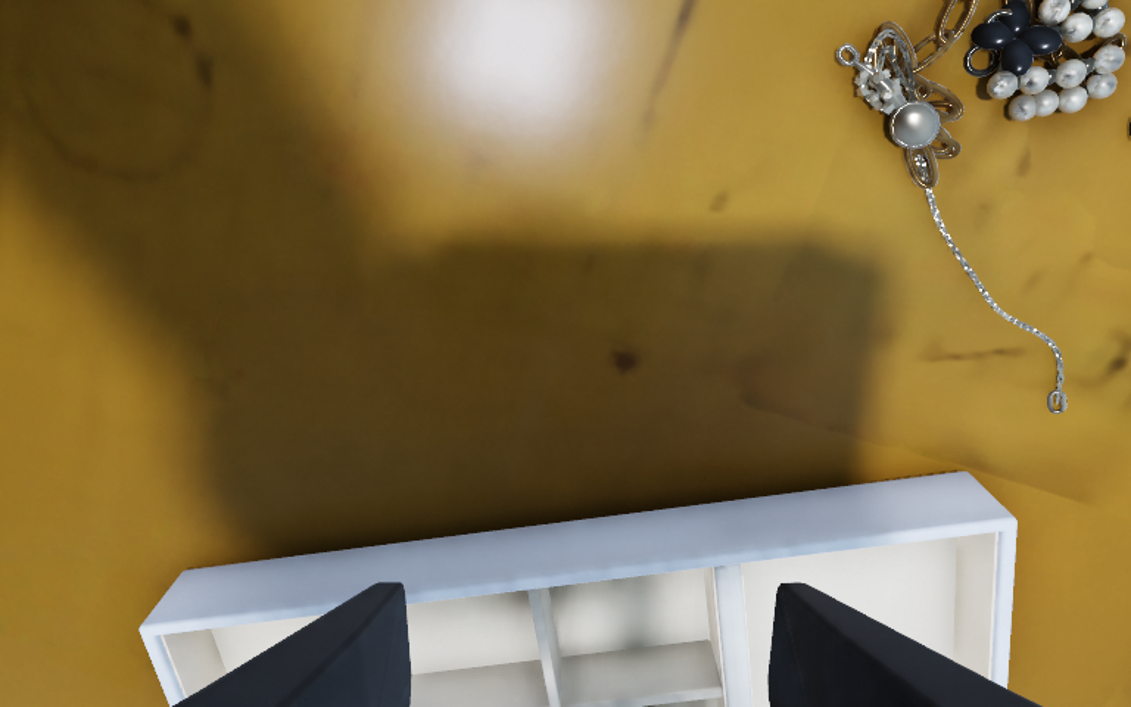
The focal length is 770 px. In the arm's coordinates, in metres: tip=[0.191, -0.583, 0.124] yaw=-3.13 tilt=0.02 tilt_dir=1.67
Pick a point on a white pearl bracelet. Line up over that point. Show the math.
White pearl bracelet: at (1071, 102)
Going straight down, the gripper lands at: (575, 317)
Gap right in the picture ≈ 0.107 m
Gap up in the picture ≈ 0.051 m
Picture right, in the arm's axes = (cos(yaw), sin(yaw)) = (cos(-3.13), sin(-3.13)) = (-1.000, -0.012)
Picture up, in the arm's axes = (-sin(yaw), cos(yaw)) = (0.012, -1.000)
Move = gap right · picture right + gap up · picture up = 0.107 · (-1.000, -0.012) + 0.051 · (0.012, -1.000) = (-0.106, -0.052) m
Goal = tip + move = (0.191, -0.583) + (-0.106, -0.052) = (0.085, -0.635) m
Distance to move = √((-0.106)² + (-0.052)²) = 0.118 m
Lined up already (within 0.02 m)? 0.118 ≥ 0.02, so no
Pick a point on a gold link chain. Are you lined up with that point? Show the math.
Gold link chain: at (946, 44)
Going straight down, the gripper lands at: (575, 317)
Gap right in the picture ≈ 0.080 m
Gap up in the picture ≈ 0.063 m
Picture right, in the arm's axes = (cos(yaw), sin(yaw)) = (cos(-3.13), sin(-3.13)) = (-1.000, -0.012)
Picture up, in the arm's axes = (-sin(yaw), cos(yaw)) = (0.012, -1.000)
Move = gap right · picture right + gap up · picture up = 0.080 · (-1.000, -0.012) + 0.063 · (0.012, -1.000) = (-0.079, -0.064) m
Goal = tip + move = (0.191, -0.583) + (-0.079, -0.064) = (0.112, -0.647) m
Distance to move = √((-0.079)² + (-0.064)²) = 0.102 m
Lined up (within 0.02 m)? 0.102 ≥ 0.02, so no
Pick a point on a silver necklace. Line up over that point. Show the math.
Silver necklace: at (922, 124)
Going straight down, the gripper lands at: (575, 317)
Gap right in the picture ≈ 0.075 m
Gap up in the picture ≈ 0.047 m
Picture right, in the arm's axes = (cos(yaw), sin(yaw)) = (cos(-3.13), sin(-3.13)) = (-1.000, -0.012)
Picture up, in the arm's axes = (-sin(yaw), cos(yaw)) = (0.012, -1.000)
Move = gap right · picture right + gap up · picture up = 0.075 · (-1.000, -0.012) + 0.047 · (0.012, -1.000) = (-0.074, -0.048) m
Goal = tip + move = (0.191, -0.583) + (-0.074, -0.048) = (0.117, -0.631) m
Distance to move = √((-0.074)² + (-0.048)²) = 0.088 m
Lined up already (within 0.02 m)? 0.088 ≥ 0.02, so no
